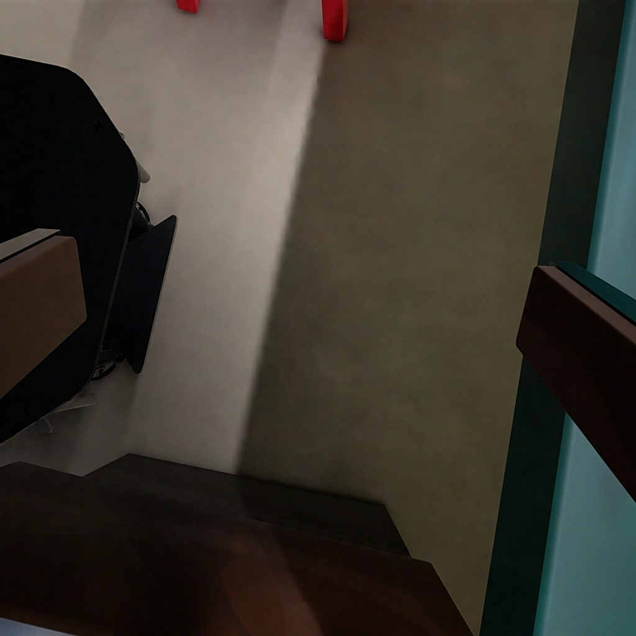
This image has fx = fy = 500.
Answer this for the image: the spot at <71, 220> closer to the camera than the red stool at pixel <331, 10>? Yes or no?

yes

Which is closer to where the photo was taken from, the spot at <497, 36> or the spot at <43, 354>?

spot at <43, 354>

Between the spot at <473, 522> and the red stool at pixel <331, 10>, how far is it in cm?

99.0

I'd like to know the distance between the spot at <497, 36> and the spot at <290, 245>. Answer in cm.

60.3

From the camera, how far is the spot at <477, 479> in cm?

93.3

